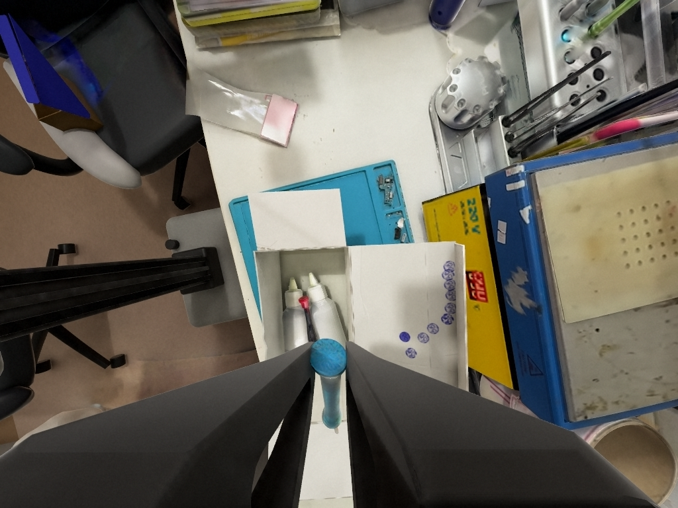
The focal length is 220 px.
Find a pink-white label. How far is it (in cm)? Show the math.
Position in the image: (281, 126)
Opposite edges: (273, 139), (285, 98)
Size in the image = sqrt((285 - 273)^2 + (139 - 98)^2) = 43 px
Real size ≈ 5.7 cm
Depth = focal length * real size / size in the image = 220 * 5.7 / 43 = 29.2 cm
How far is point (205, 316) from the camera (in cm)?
91.5
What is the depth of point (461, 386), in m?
0.17
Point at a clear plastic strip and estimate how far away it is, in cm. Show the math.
Position in the image: (248, 110)
Opposite edges: (186, 87), (268, 110)
Size in the image = sqrt((268 - 186)^2 + (110 - 87)^2) = 85 px
Real size ≈ 11.3 cm
Depth = focal length * real size / size in the image = 220 * 11.3 / 85 = 29.2 cm
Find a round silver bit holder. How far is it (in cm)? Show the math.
Position in the image: (467, 94)
Opposite edges: (450, 72), (490, 111)
Size in the image = sqrt((490 - 450)^2 + (111 - 72)^2) = 56 px
Real size ≈ 6.6 cm
Depth = focal length * real size / size in the image = 220 * 6.6 / 56 = 25.9 cm
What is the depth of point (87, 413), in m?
1.04
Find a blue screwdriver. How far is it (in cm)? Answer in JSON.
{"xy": [334, 358], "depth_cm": 7.6}
